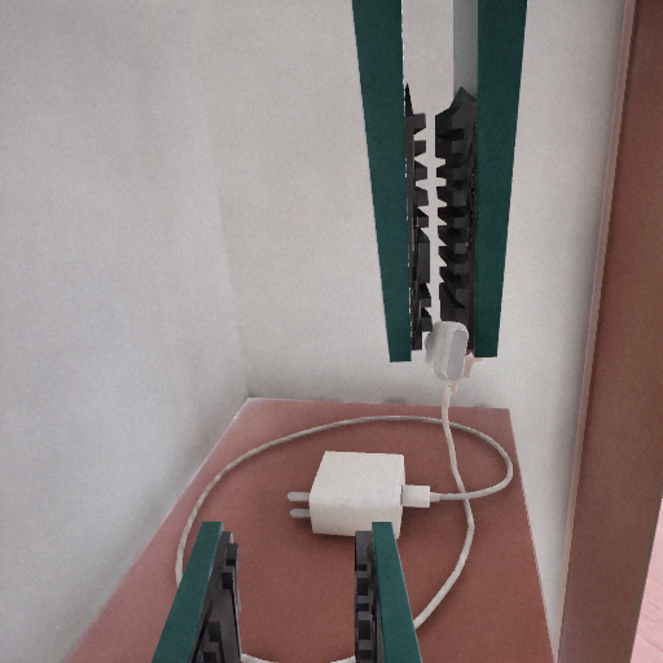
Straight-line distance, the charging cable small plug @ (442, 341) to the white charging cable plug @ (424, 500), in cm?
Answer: Estimated: 24.9 centimetres.
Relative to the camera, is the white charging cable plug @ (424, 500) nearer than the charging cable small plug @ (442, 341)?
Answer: Nope.
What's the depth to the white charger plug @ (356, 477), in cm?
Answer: About 32.4 centimetres from the camera.
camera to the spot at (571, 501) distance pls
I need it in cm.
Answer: 44.5 centimetres from the camera.
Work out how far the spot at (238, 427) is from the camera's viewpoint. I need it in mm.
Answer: Estimated at 439 millimetres.
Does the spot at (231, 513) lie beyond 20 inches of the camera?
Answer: Nope.
